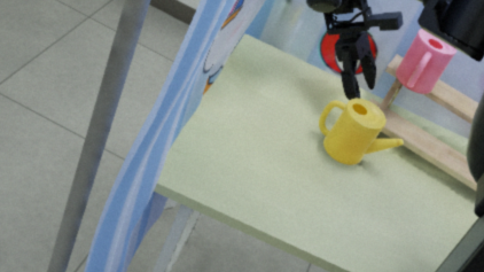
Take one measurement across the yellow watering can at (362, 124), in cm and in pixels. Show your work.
Actual span ≈ 14.6 cm
Edges: (323, 141), (384, 115)
Span in pixels = √((384 − 323)² + (141 − 115)²) = 66 px
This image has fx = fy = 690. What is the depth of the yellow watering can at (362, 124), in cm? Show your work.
Depth = focal length × actual span / span in pixels = 690 × 14.6 / 66 = 152.6 cm
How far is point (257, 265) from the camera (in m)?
2.175
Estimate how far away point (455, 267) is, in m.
1.079
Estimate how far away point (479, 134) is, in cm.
114.8
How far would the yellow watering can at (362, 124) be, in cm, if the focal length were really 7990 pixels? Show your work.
Depth = focal length × actual span / span in pixels = 7990 × 14.6 / 66 = 1767.5 cm
